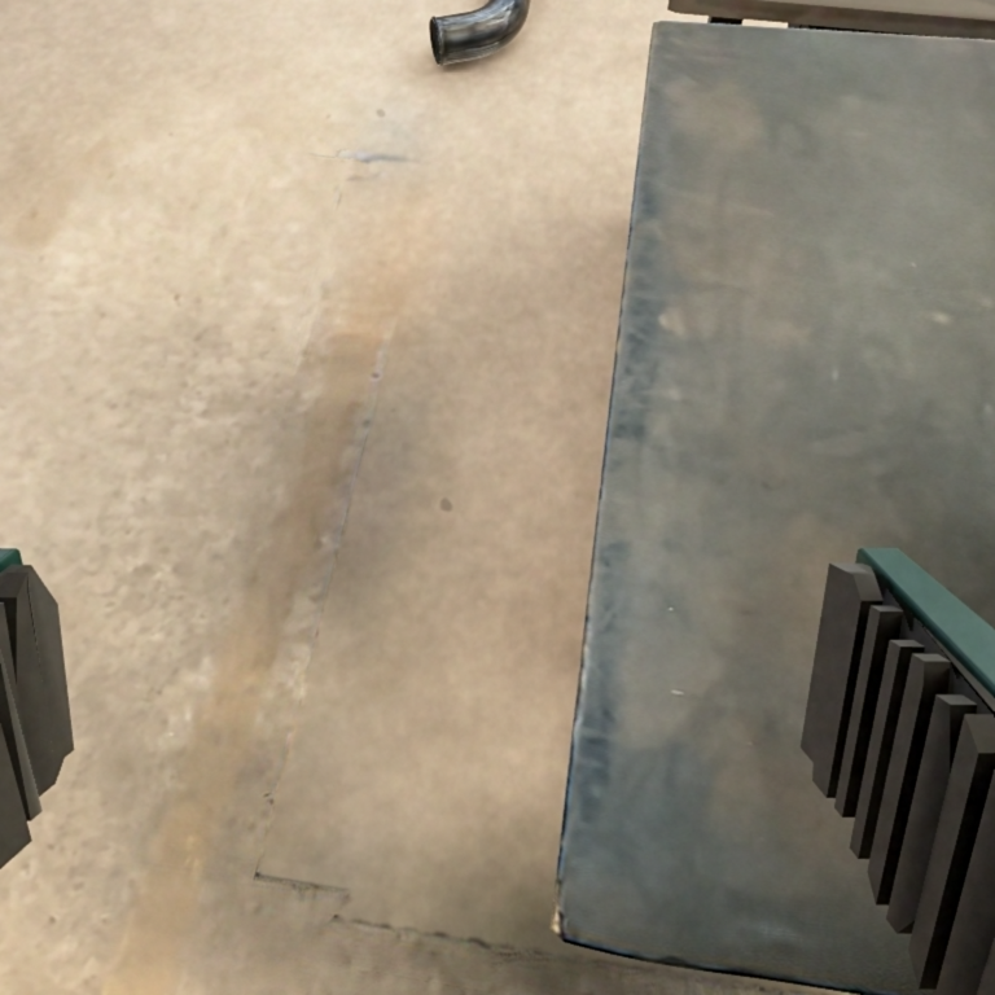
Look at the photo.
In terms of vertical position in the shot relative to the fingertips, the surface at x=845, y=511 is further up.
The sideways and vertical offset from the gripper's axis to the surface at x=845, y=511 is 185 mm right and 115 mm down.
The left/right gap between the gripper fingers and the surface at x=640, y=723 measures 72 mm right.
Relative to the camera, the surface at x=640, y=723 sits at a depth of 385 mm.
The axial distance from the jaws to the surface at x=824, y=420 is 360 mm.
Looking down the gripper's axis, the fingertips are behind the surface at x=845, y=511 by 319 mm.
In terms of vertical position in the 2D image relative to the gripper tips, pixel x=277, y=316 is further up.
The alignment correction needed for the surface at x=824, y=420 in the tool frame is 184 mm right and 79 mm down.
